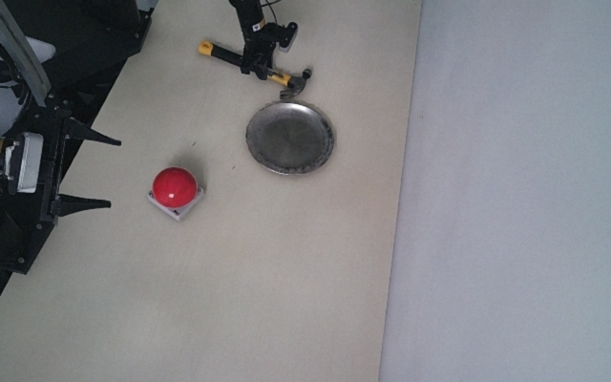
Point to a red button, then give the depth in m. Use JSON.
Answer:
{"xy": [170, 193], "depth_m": 1.001}

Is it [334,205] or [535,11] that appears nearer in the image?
[535,11]

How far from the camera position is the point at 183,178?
40.00 inches

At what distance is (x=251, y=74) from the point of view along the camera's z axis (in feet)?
4.167

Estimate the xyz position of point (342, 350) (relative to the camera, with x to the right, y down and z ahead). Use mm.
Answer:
(69, 298, 959)

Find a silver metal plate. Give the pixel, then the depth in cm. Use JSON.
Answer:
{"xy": [279, 128], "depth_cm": 119.8}

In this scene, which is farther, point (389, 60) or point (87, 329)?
point (389, 60)

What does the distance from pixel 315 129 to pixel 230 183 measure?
0.812 ft

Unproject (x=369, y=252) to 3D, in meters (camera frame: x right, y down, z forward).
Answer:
(0.134, 0.128, 1.068)

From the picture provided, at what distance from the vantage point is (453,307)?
0.640 metres

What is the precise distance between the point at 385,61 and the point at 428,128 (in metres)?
0.396

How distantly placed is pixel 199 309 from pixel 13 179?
426 millimetres

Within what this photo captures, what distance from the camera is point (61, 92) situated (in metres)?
1.256

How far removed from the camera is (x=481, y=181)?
25.50 inches

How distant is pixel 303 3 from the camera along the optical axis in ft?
4.675

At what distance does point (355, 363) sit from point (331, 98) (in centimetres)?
63.0

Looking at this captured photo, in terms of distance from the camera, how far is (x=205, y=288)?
3.231 ft

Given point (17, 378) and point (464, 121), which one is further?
point (17, 378)

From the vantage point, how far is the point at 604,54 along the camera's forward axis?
42.7cm
